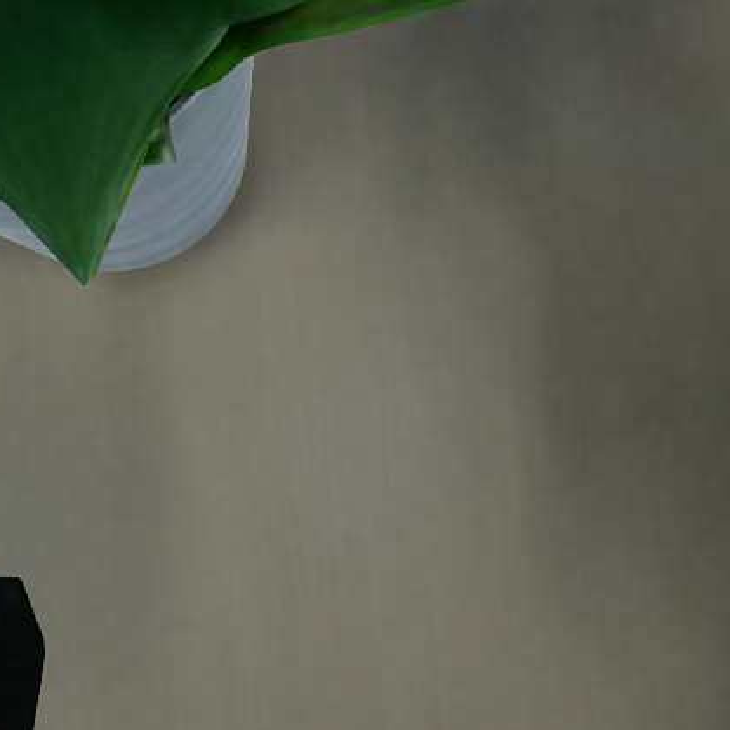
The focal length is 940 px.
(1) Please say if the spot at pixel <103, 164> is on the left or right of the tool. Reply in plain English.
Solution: For the spot at pixel <103, 164>, it's left.
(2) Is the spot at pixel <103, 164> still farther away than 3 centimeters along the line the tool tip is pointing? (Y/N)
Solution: Y
